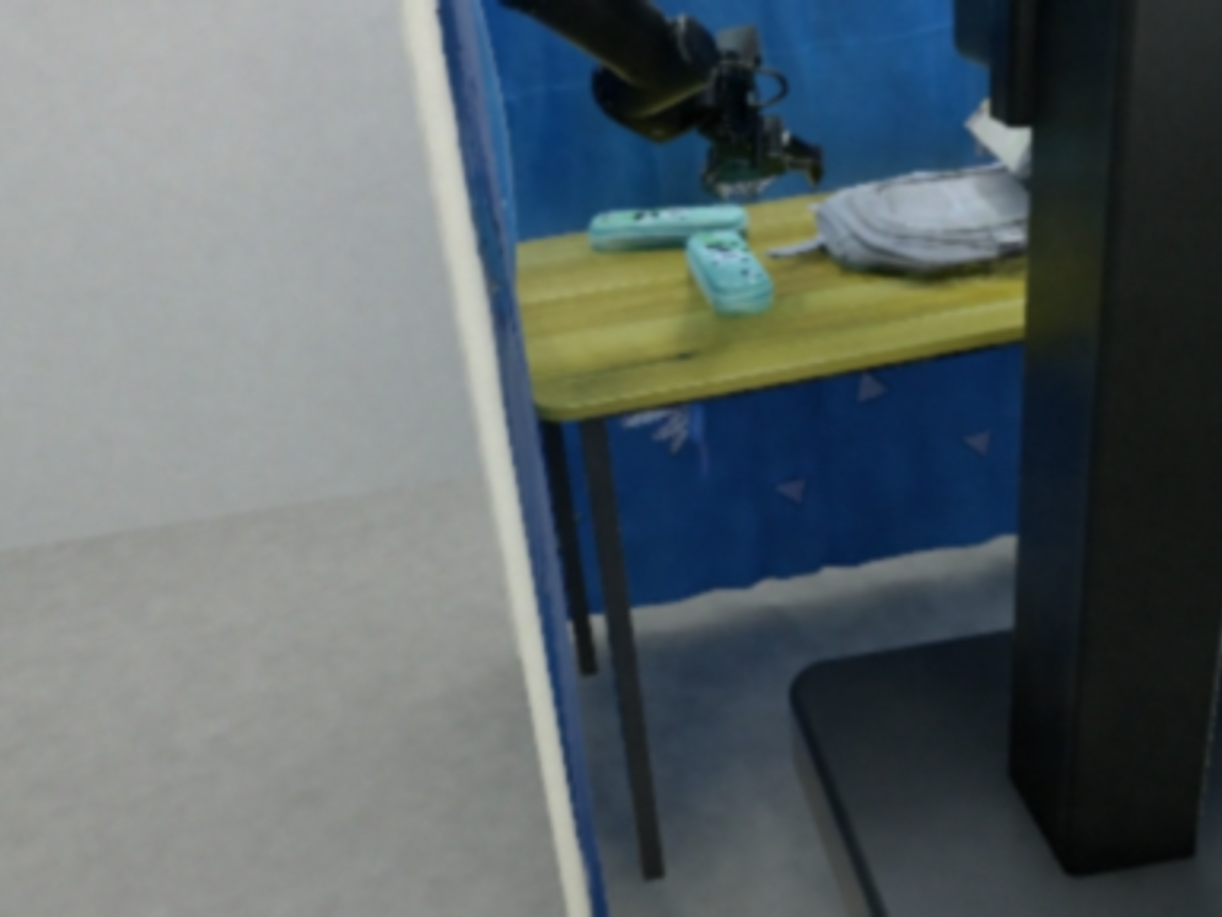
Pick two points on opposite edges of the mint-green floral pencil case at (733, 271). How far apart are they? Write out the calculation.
Real span ≈ 7.8 cm
Endpoints: (700, 288), (757, 259)
Apparent span = √((757 − 700)² + (288 − 259)²) = 64 px
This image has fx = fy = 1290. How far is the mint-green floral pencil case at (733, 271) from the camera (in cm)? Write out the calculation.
Depth = focal length × real span ÷ apparent span = 1290 × 7.8 ÷ 64 = 157.2 cm
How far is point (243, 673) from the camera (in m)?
2.292
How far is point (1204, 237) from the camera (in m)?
1.070
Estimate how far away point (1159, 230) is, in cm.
106.3
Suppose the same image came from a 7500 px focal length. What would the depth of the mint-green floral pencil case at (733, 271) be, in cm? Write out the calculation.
Depth = focal length × real span ÷ apparent span = 7500 × 7.8 ÷ 64 = 914.1 cm
